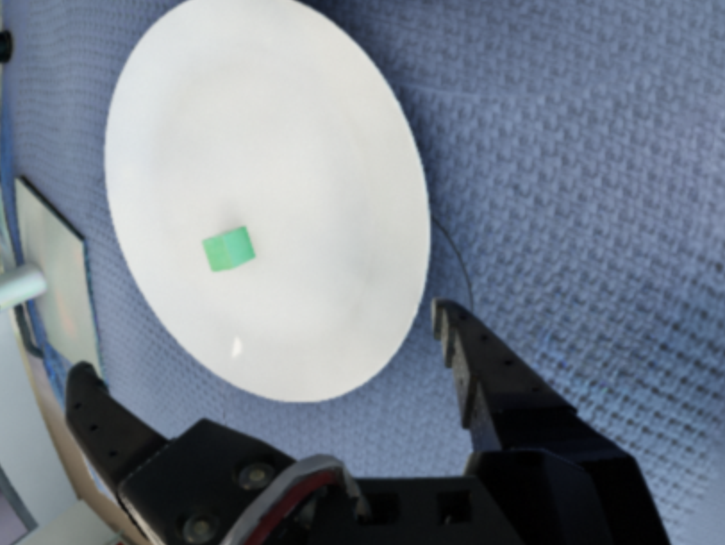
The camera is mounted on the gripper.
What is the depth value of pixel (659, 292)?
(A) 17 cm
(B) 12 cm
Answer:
A
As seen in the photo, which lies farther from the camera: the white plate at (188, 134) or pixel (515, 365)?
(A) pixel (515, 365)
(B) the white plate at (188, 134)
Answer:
B
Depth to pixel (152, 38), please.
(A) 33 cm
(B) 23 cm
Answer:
B
